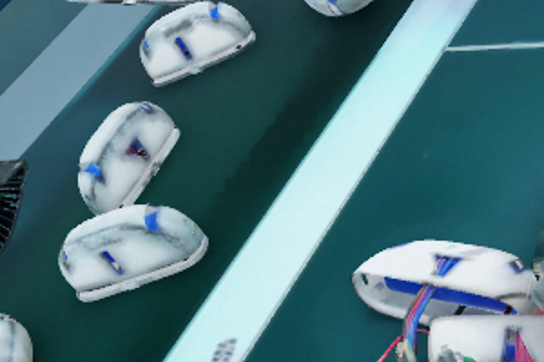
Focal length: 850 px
[request] Judging by the image, how wide do you think the white shell at x=165, y=227 is, in metres?
[reply] 0.043
[request] The white shell at x=165, y=227: how long, in metres?
[reply] 0.091
